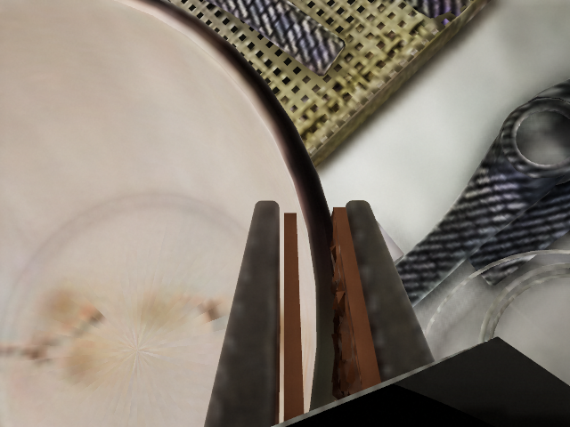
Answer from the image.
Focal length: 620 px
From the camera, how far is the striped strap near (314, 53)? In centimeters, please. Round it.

29 cm.

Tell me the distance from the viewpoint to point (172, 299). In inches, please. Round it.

7 in.

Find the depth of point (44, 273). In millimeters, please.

196 mm.

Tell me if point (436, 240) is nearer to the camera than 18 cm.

No.

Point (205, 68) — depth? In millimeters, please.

122 mm.

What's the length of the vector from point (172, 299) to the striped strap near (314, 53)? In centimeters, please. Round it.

16 cm.

